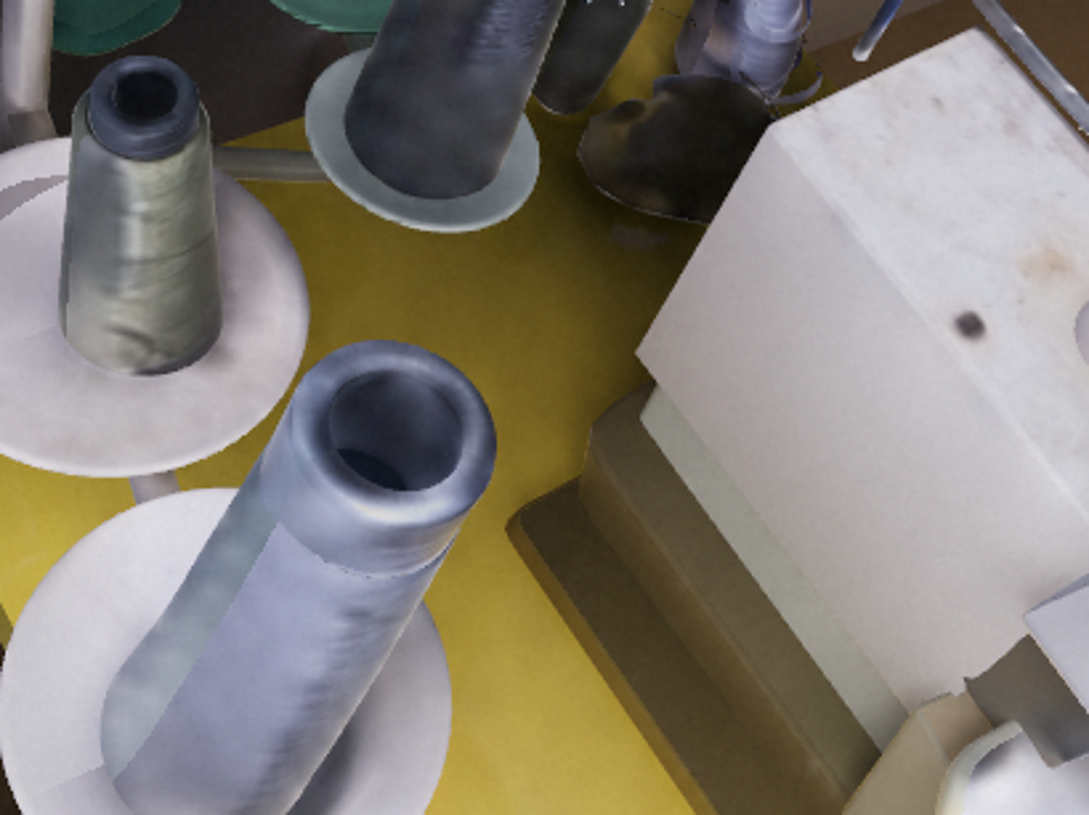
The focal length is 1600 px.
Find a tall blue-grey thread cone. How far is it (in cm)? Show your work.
Position in the image: (192, 728)
Edge pixels: (210, 539), (389, 652)
Apparent span = √((389 − 210)² + (652 − 539)²) = 212 px
Physical span ≈ 4.8 cm
Depth = focal length × physical span ÷ apparent span = 1600 × 4.8 ÷ 212 = 36.2 cm
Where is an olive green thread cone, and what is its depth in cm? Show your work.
Position in the image: (136, 134)
Edge pixels: (63, 216), (215, 216)
Apparent span = 215 − 63 = 152 px
Physical span ≈ 4.2 cm
Depth = focal length × physical span ÷ apparent span = 1600 × 4.2 ÷ 152 = 44.2 cm
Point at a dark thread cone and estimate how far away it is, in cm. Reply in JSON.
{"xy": [460, 57], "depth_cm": 54.5}
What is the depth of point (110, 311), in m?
0.473
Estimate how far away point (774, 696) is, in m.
0.588
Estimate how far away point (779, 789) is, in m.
0.616
